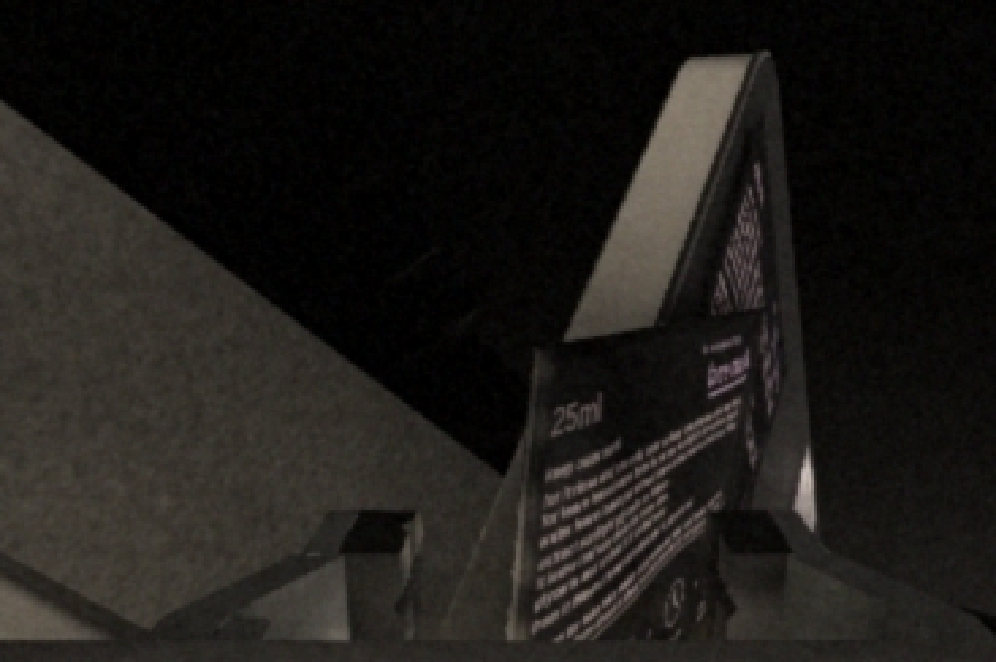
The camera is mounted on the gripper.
- What is the lateral distance, with direction, from the gripper tips to the surface at (652, 598)? Report lengths in cm. Leave out the unit. Use signs: + is right.
= 2.3
- the surface at (755, 335) less than 20 centimetres from the end effector fingertips
Write 1 for yes and 0 for no.
= 1
- What's the horizontal offset of the surface at (579, 530) from the tool tip in this view? Report lengths in cm. Leave out the unit. Positive means right.
= 0.3
- Need the vertical delta between the gripper's pointing axis and the surface at (652, 598) in gripper coordinates. Report lengths in cm. Leave out the unit. Count up as positive.
= -4.0
- How far ahead of the fingertips, along the approach axis, is the surface at (579, 530)? Report lengths in cm. Leave out the unit.
= 0.8
